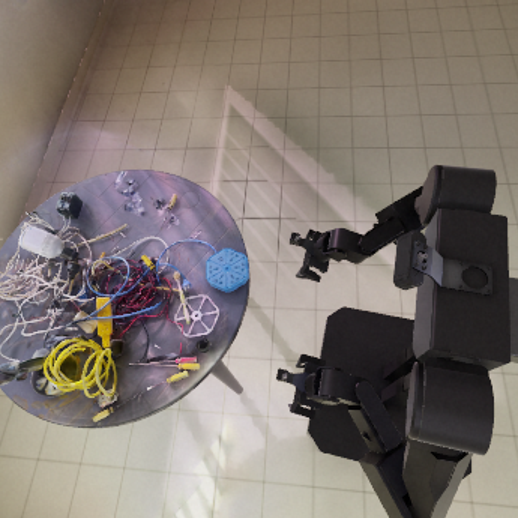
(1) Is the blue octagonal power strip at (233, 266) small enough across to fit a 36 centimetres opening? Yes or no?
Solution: Yes.
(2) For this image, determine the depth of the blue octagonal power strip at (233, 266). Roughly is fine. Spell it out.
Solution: One hundred twenty-eight centimetres.
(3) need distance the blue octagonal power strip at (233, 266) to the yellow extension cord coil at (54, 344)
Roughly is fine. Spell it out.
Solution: Sixty-one centimetres.
